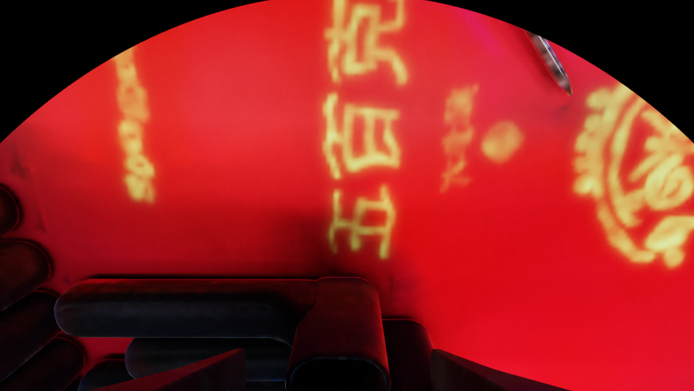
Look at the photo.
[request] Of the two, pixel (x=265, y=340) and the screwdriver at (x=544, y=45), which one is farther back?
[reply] pixel (x=265, y=340)
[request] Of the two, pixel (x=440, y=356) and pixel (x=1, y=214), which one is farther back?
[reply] pixel (x=1, y=214)
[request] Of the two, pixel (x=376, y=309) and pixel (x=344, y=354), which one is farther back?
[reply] pixel (x=376, y=309)
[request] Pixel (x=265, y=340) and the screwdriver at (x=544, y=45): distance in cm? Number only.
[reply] 15.3
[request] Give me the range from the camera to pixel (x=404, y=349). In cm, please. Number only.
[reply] 13.3
